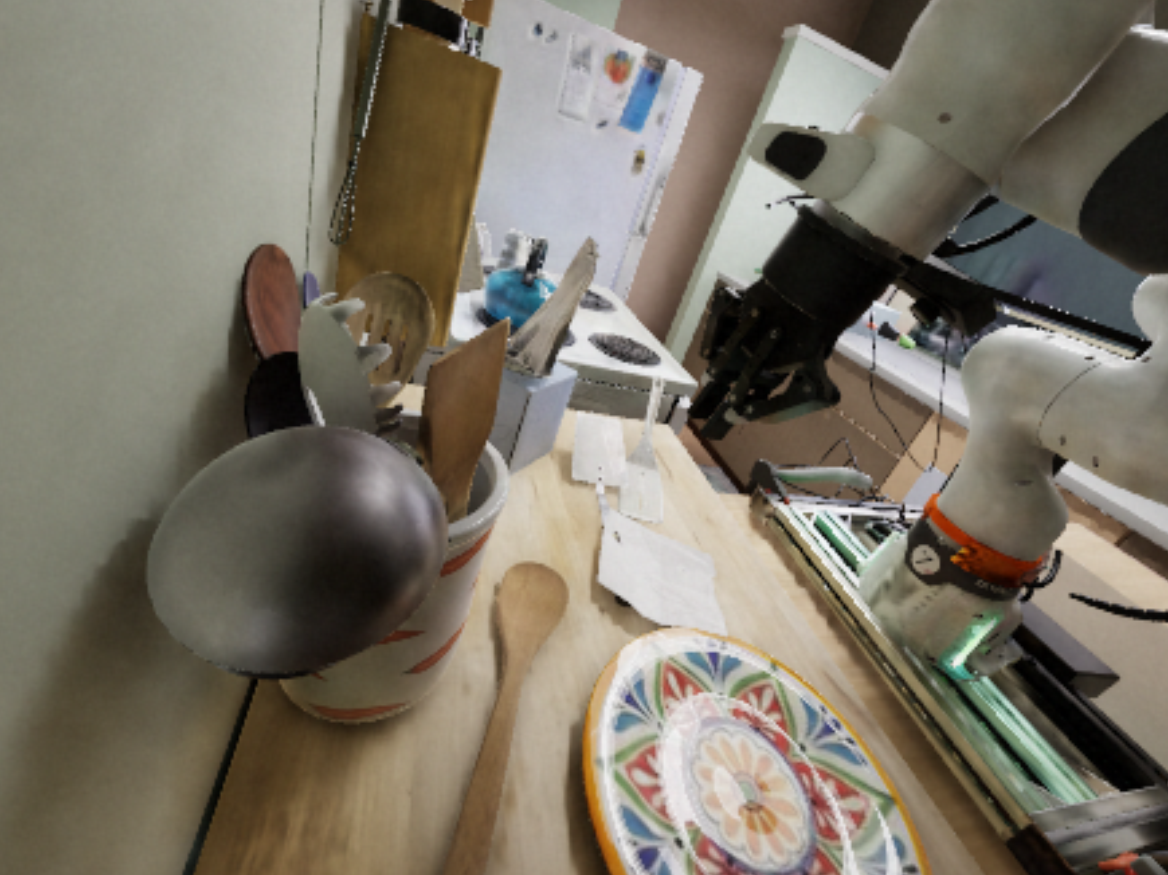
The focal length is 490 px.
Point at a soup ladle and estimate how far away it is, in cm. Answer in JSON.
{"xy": [299, 548], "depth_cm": 13.4}
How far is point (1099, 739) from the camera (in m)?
0.573
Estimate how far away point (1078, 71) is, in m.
0.231
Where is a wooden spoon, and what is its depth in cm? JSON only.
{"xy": [522, 589], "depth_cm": 47.8}
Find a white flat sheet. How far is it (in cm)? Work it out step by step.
Pixel: (669, 573)
Edge pixels: (601, 549), (719, 605)
Size in the image = sqrt((719 - 601)**2 + (605 - 549)**2) = 131 px
Actual size ~ 14.3 cm
Depth = focal length * actual size / size in the image = 490 * 14.3 / 131 = 53.5 cm
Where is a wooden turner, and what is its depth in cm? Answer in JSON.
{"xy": [452, 428], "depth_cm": 23.1}
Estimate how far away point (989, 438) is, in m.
0.551
